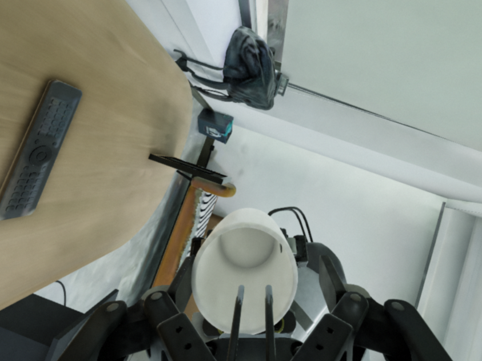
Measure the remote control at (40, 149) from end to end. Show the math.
True size ≈ 18.2 cm
Edge pixels: (9, 218), (69, 85)
Apparent size = √((69 - 9)² + (218 - 85)²) = 146 px
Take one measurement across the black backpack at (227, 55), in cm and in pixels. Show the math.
True size ≈ 34.7 cm
Edge pixels: (218, 99), (233, 32)
Apparent size = √((233 - 218)² + (99 - 32)²) = 69 px
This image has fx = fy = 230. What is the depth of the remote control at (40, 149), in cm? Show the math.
Distance = focal length · true size / apparent size = 230 · 18.2 / 146 = 28.7 cm
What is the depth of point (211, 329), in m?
0.289
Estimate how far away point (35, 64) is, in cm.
26.5
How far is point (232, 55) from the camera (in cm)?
102.9
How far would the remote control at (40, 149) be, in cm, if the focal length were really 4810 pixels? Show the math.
Distance = focal length · true size / apparent size = 4810 · 18.2 / 146 = 599.6 cm
